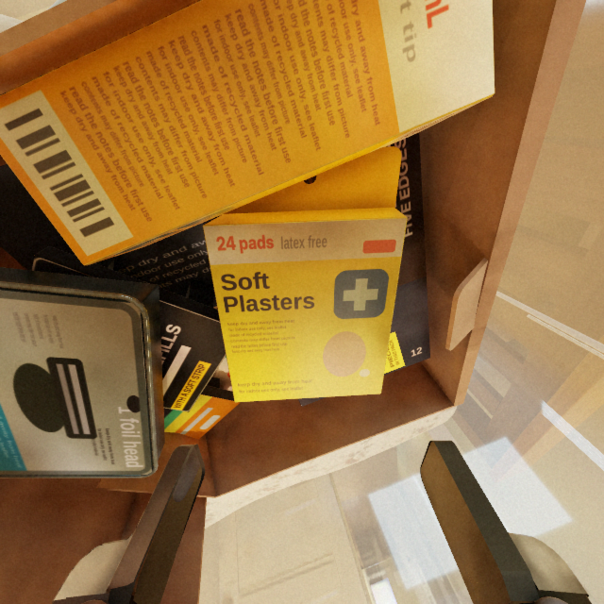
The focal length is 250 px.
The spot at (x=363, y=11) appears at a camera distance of 6.0 centimeters.
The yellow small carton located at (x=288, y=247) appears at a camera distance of 9.8 centimeters.
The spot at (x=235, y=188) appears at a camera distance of 7.3 centimeters.
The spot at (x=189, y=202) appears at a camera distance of 7.3 centimeters.
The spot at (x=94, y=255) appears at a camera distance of 7.6 centimeters.
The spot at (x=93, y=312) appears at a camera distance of 9.1 centimeters.
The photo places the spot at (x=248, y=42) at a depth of 6.1 centimeters.
